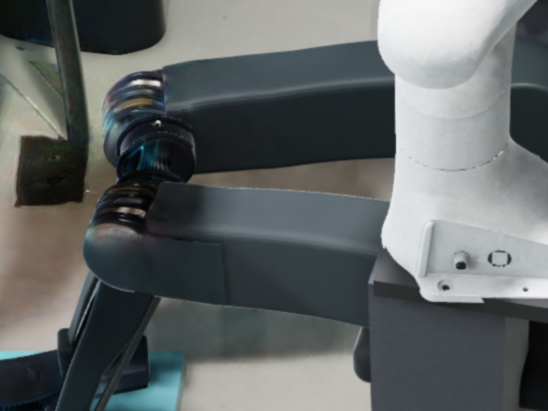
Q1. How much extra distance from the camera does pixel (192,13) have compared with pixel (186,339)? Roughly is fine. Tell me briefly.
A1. 52 cm farther.

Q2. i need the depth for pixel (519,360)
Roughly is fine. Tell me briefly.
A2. 257 cm or so.

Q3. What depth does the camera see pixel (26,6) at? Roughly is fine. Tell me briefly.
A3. The depth is 372 cm.

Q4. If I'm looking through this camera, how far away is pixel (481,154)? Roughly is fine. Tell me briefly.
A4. Looks like 230 cm.

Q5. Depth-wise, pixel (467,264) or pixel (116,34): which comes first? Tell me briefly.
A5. Pixel (467,264) is closer.

